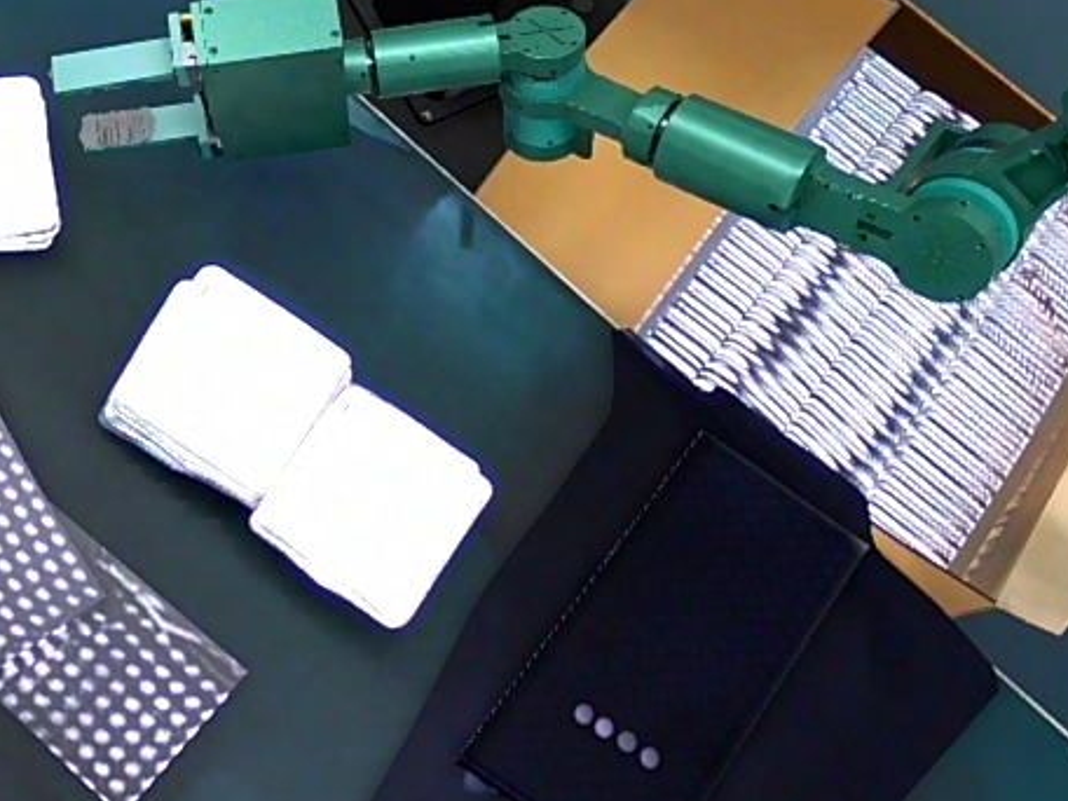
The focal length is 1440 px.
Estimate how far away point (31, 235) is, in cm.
96.9
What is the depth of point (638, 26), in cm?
144.0
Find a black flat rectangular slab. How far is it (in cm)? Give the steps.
Position in the image: (682, 659)
Edges: (578, 595), (756, 720)
Apparent size = √((756 - 578)² + (720 - 595)²) = 218 px
Real size ≈ 15.1 cm
Distance from the camera = focal length · real size / apparent size = 1440 · 15.1 / 218 = 99.7 cm
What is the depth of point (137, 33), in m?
1.084
